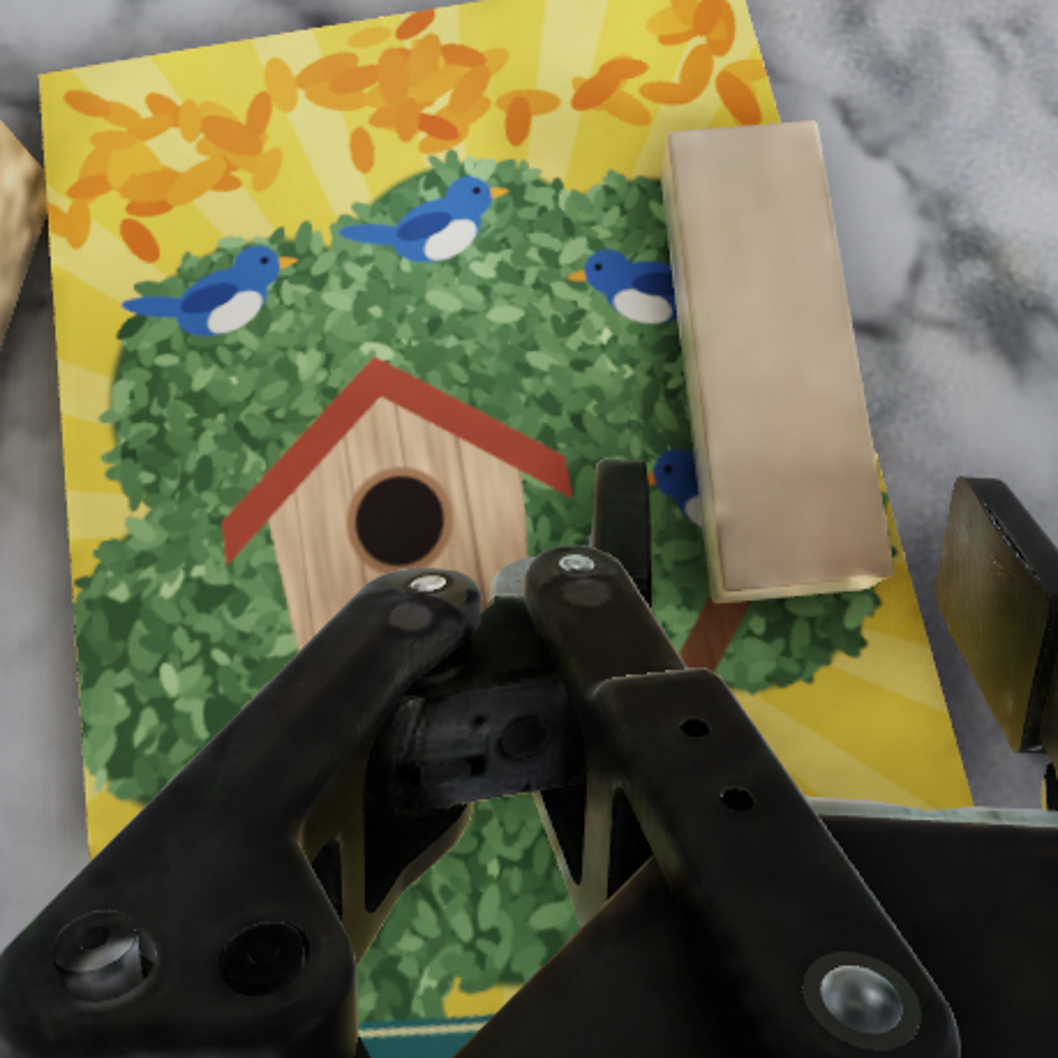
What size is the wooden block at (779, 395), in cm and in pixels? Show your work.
True size ≈ 7.6 cm
Opposite edges: (747, 124), (803, 595)
Size in the image = √((803 − 747)² + (595 − 124)²) = 474 px
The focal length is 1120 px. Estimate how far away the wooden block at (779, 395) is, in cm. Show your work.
Depth = focal length × true size / size in the image = 1120 × 7.6 / 474 = 18.0 cm
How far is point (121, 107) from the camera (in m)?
0.200
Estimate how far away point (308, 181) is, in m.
0.196
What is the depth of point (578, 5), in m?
0.207
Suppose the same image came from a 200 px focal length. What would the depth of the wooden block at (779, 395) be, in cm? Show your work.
Depth = focal length × true size / size in the image = 200 × 7.6 / 474 = 3.2 cm
